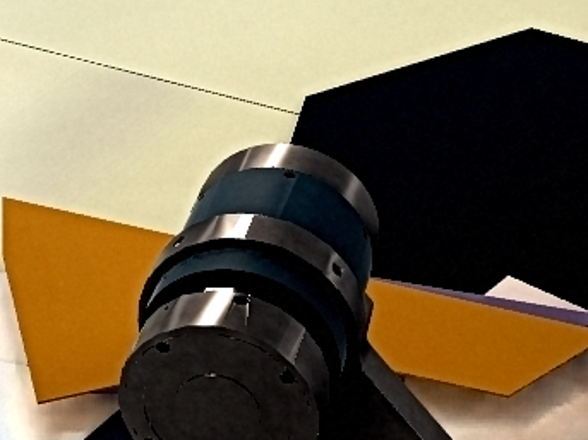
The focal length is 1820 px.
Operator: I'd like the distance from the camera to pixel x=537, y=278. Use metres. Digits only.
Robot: 1.6
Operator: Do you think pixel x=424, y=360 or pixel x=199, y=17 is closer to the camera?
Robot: pixel x=424, y=360
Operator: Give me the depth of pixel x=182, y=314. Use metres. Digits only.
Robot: 0.5
